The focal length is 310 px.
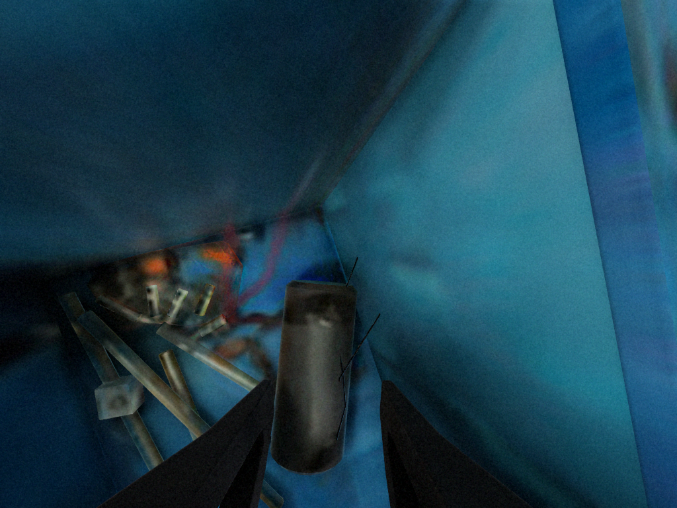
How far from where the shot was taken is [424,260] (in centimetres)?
7.4

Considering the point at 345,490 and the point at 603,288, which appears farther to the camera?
the point at 345,490

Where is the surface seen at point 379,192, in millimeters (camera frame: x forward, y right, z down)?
(84, 11, -17)

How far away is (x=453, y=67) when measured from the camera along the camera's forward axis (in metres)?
0.05

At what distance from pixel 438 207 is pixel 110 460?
14.9 centimetres

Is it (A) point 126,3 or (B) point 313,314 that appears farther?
(B) point 313,314

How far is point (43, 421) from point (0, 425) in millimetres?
13

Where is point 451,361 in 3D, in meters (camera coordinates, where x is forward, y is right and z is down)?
(0.077, 0.028, 0.027)

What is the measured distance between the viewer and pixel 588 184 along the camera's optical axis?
3.6 cm

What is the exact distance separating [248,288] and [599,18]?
0.404ft

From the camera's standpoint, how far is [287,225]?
5.22 inches

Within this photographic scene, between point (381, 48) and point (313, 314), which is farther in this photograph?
point (313, 314)

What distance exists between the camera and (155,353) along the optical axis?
12.1 cm

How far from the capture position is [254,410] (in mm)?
79

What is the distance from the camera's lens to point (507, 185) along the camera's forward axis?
0.05 m

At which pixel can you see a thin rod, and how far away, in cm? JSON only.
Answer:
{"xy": [193, 426], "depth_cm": 11.4}

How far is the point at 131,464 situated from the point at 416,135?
0.15m

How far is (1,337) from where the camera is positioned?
0.09 m
